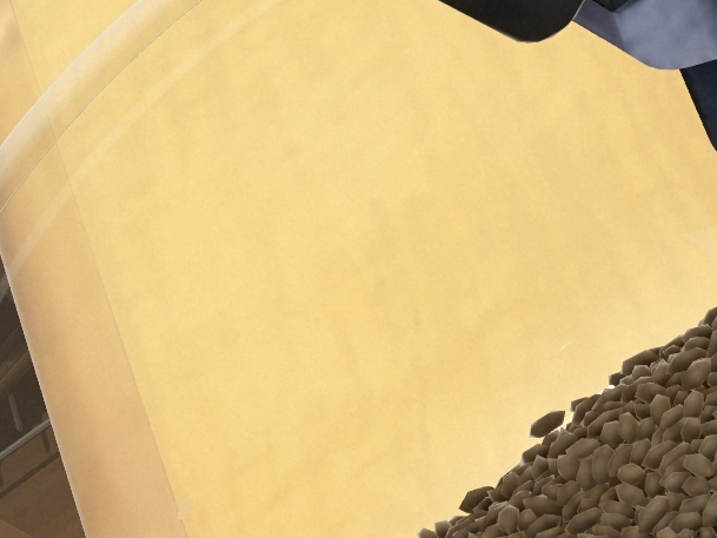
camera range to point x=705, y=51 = 46.2 centimeters
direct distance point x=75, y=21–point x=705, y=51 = 58.3 centimeters
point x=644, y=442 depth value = 52.0 centimeters
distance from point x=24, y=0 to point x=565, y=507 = 55.1 centimeters
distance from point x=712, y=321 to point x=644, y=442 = 2.2 centimeters
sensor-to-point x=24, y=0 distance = 105.4 centimeters
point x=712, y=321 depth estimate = 53.4 centimeters
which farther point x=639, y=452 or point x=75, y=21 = point x=75, y=21
